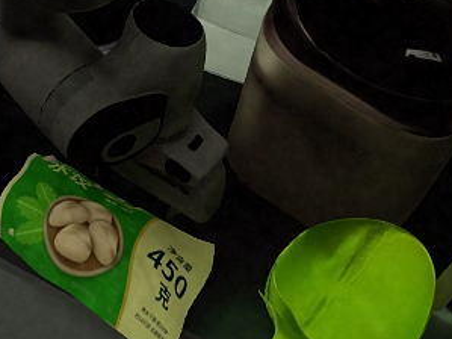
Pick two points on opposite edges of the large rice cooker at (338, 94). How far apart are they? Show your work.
Actual size ≈ 25.3 cm
Edge pixels: (257, 37), (442, 168)
Apparent size = √((442 − 257)² + (168 − 37)²) = 227 px
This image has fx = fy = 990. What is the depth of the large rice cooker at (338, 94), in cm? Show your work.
Distance from the camera = focal length × actual size / apparent size = 990 × 25.3 / 227 = 110.3 cm
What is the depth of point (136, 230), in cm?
112.1
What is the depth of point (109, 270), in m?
1.091
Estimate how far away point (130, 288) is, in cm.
108.8
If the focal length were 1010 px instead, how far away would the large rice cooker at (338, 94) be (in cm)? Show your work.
Distance from the camera = focal length × actual size / apparent size = 1010 × 25.3 / 227 = 112.6 cm
